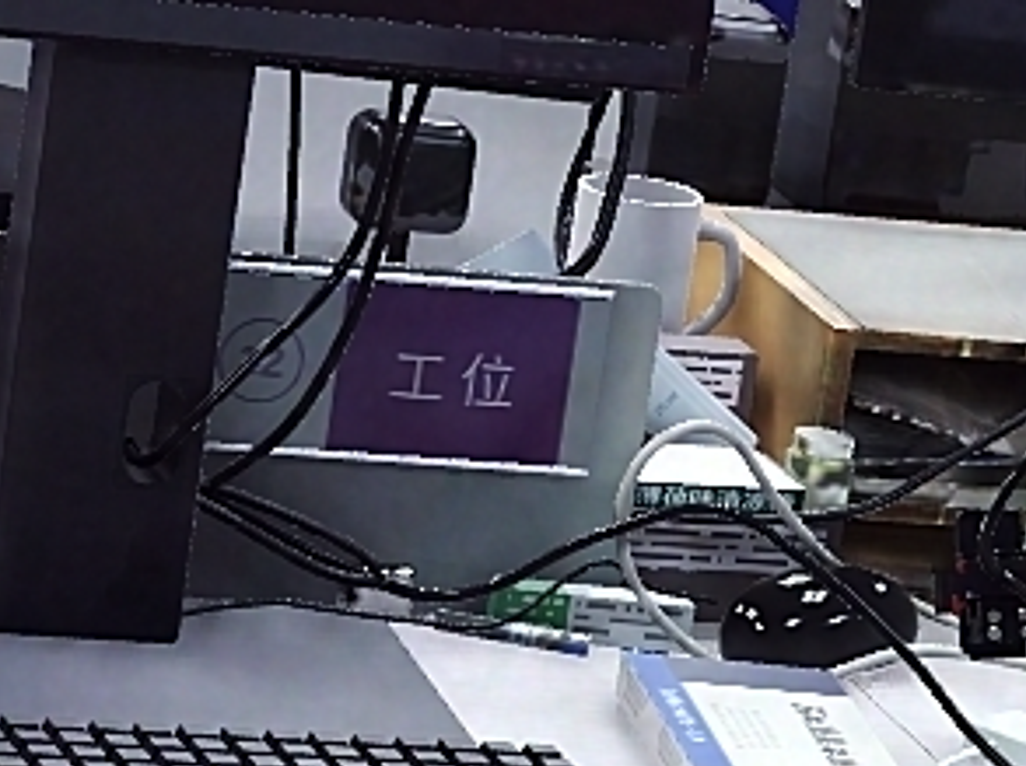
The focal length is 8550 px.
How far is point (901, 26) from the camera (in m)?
4.113
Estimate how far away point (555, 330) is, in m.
3.888
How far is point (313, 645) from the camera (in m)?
3.816
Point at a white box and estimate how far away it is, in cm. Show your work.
Position in the image: (726, 760)
Endpoints: (637, 731), (892, 756)
Span in pixels = √((892 - 637)² + (756 - 731)²) = 256 px
Physical span ≈ 11.7 cm
Distance from the camera = focal length · physical span / span in pixels = 8550 · 11.7 / 256 = 390.8 cm
